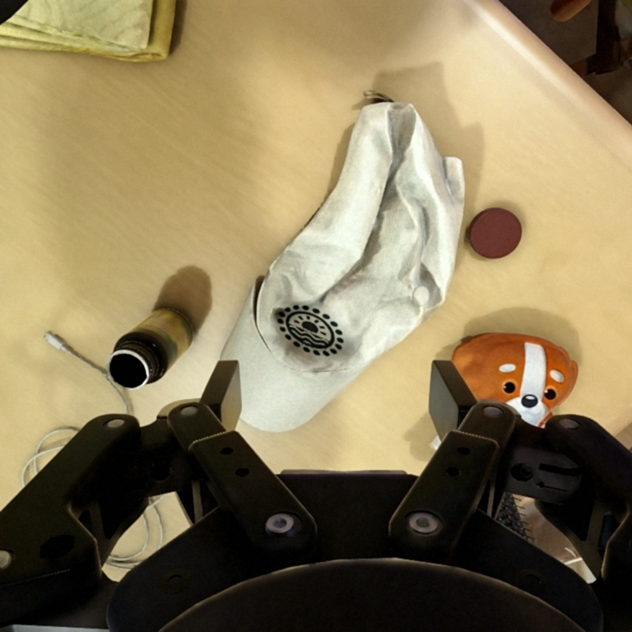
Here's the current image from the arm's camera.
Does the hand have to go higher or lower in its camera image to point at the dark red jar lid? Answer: up
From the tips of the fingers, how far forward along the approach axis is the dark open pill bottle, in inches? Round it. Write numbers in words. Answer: eight inches
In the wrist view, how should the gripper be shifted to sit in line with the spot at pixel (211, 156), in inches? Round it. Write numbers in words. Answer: left four inches, up three inches
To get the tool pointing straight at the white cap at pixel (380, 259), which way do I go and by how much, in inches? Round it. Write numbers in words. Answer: right two inches, up zero inches
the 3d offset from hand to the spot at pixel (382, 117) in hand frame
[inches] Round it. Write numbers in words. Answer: right two inches, up four inches, forward eight inches
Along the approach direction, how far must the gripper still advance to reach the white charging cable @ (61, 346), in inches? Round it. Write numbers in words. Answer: eleven inches
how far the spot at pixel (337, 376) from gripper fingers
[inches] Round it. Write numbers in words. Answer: nine inches
